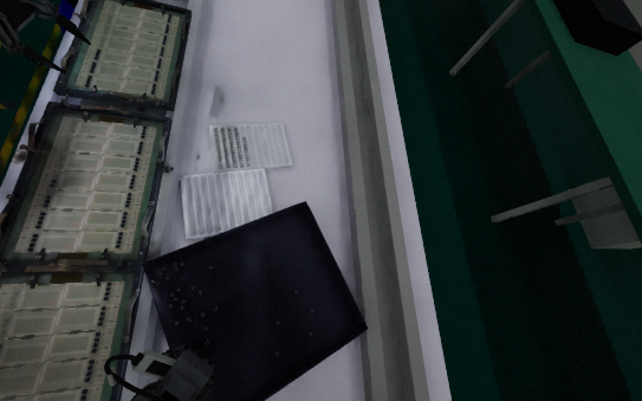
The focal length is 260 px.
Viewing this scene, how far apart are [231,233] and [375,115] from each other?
619 millimetres

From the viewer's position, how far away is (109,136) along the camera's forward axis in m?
0.61

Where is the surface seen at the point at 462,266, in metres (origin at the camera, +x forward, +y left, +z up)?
(1.653, -0.897, -0.416)

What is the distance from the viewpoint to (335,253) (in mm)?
729

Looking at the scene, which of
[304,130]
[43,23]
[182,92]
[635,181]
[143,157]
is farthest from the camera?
[43,23]

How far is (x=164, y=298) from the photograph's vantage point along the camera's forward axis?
524 millimetres

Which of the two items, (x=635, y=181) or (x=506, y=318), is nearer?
(x=635, y=181)

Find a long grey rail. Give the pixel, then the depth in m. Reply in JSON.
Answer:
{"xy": [386, 349], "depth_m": 0.678}

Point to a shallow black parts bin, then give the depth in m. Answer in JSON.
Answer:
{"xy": [245, 270], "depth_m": 0.585}

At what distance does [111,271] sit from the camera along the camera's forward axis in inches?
20.27

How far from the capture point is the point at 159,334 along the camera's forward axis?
0.56 m

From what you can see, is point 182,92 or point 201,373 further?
point 182,92

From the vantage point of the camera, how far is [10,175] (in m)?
0.53

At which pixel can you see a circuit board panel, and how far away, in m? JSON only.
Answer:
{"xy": [92, 64], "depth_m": 0.653}

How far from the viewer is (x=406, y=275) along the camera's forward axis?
72.3 centimetres

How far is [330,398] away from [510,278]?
1664 millimetres

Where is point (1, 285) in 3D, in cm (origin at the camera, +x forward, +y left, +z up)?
(47.0, 56.8, -15.1)

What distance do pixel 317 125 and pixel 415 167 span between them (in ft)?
3.86

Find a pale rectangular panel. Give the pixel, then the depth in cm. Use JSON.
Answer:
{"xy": [38, 211], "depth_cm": 52.3}

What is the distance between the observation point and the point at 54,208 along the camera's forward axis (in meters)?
0.53

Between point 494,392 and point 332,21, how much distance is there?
201.6 cm
